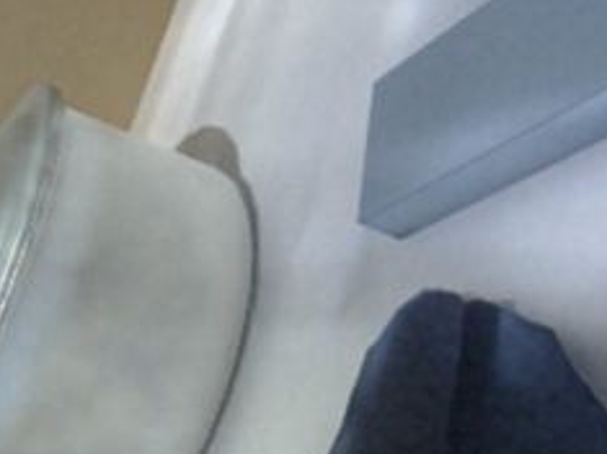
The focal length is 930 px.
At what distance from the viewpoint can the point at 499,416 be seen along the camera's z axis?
20.7cm

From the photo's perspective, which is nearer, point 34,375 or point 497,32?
point 497,32

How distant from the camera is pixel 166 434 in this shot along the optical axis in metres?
0.330

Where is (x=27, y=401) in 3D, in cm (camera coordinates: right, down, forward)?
(-8.5, 5.3, 30.9)

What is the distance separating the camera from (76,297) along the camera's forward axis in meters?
0.314

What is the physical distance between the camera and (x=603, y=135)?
21.3 cm

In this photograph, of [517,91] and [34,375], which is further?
[34,375]

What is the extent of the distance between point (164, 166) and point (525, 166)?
17.2cm

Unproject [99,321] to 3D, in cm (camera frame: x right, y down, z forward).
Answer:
(-6.6, 3.0, 31.6)

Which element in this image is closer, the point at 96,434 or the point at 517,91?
the point at 517,91

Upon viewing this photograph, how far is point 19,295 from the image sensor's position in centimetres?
30.5

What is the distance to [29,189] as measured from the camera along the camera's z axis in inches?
12.28

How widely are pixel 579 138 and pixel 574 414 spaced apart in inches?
2.52

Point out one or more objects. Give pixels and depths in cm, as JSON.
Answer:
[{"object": "metal pot", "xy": [40, 432], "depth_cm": 31.4}]

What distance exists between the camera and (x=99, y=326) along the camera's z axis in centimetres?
31.6

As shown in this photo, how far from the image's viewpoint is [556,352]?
0.665ft

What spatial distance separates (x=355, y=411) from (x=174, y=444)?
0.569 feet
